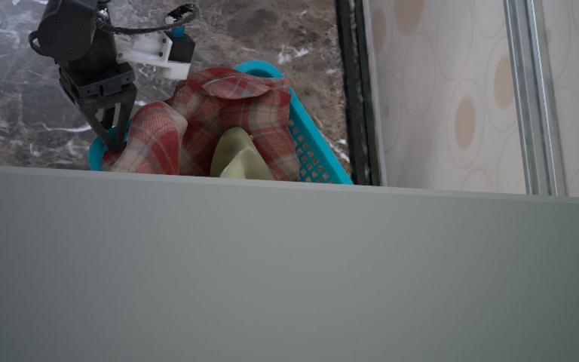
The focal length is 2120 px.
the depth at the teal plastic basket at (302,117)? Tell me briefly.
Roughly 245 cm from the viewpoint.
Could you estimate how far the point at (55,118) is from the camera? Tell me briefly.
About 247 cm.
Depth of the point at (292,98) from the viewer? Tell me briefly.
It's 246 cm away.
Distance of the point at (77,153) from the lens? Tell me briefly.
The camera is 246 cm from the point at (77,153).
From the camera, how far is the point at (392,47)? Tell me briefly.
Around 262 cm.
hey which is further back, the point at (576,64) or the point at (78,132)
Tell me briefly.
The point at (78,132), by depth.
